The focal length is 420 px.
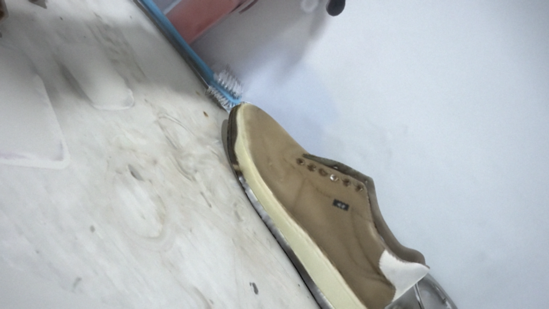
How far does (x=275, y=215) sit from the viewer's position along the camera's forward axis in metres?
0.444

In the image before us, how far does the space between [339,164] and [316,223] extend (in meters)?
0.087

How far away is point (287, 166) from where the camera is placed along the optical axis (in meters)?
0.457

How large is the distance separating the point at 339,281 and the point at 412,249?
0.097 metres

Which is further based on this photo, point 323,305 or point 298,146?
point 298,146

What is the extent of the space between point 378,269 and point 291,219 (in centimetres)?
10.2

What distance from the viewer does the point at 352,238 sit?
0.434m

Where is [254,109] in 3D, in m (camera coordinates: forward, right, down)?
(0.498, -0.023, -0.054)

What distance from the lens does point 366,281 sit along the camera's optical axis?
0.435 m

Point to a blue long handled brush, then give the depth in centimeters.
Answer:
(228, 93), 55.1 centimeters

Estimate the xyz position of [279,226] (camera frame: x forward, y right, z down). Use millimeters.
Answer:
(446, 5, 77)

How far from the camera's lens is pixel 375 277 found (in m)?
0.432

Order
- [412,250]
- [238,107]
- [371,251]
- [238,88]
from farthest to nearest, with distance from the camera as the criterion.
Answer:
[238,88]
[238,107]
[412,250]
[371,251]

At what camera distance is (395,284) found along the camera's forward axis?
433 mm

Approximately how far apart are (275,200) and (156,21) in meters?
0.271

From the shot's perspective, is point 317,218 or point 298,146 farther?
point 298,146

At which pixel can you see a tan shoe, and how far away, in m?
[291, 190], 0.446 m

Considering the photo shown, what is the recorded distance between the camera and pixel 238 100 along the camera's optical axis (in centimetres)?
56.7

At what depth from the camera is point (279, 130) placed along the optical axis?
488 millimetres
